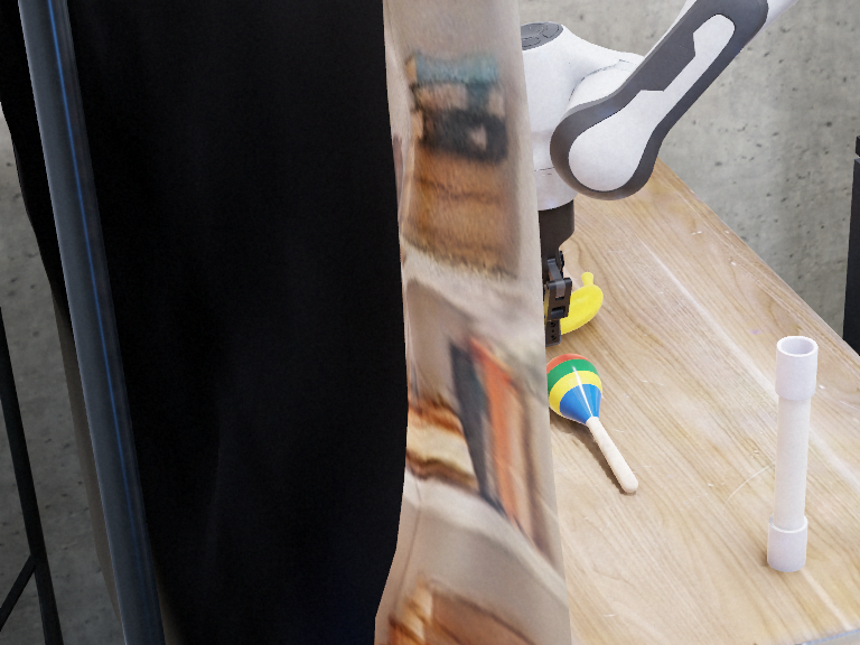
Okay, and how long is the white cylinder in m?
It measures roughly 0.05 m.
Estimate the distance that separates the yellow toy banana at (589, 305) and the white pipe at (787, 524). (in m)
The distance is about 0.45 m.
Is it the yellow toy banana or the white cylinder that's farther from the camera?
The yellow toy banana is more distant.
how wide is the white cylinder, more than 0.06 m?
no
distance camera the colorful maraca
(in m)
1.90 m.
